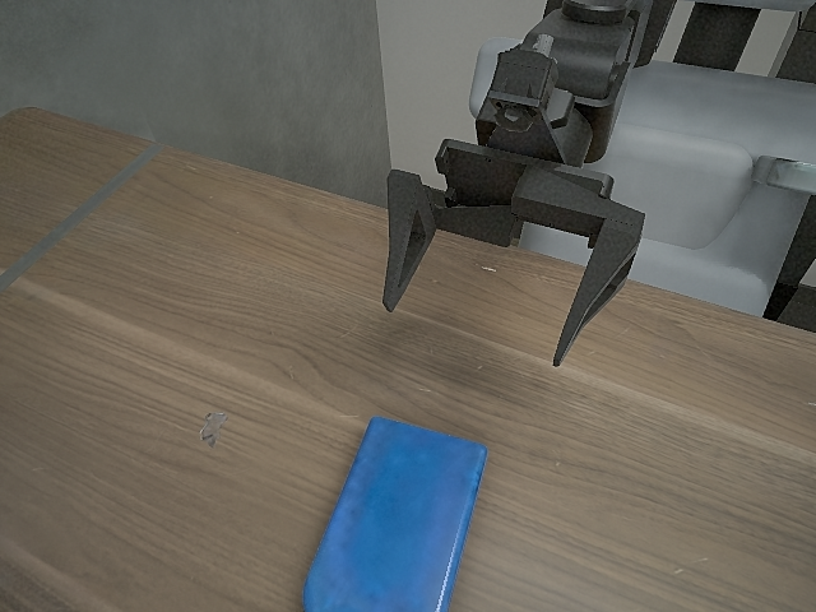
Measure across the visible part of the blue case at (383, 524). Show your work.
Physical span ≈ 8.4 cm
Edge pixels: (332, 511), (465, 545)
Span in the image = √((465 - 332)² + (545 - 511)²) = 137 px
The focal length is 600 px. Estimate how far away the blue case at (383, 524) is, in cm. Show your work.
Depth = focal length × physical span / span in the image = 600 × 8.4 / 137 = 36.8 cm
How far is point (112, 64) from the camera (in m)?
0.846
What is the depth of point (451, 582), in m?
0.348
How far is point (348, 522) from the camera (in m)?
0.371
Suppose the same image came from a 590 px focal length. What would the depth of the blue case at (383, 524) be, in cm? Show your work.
Depth = focal length × physical span / span in the image = 590 × 8.4 / 137 = 36.2 cm
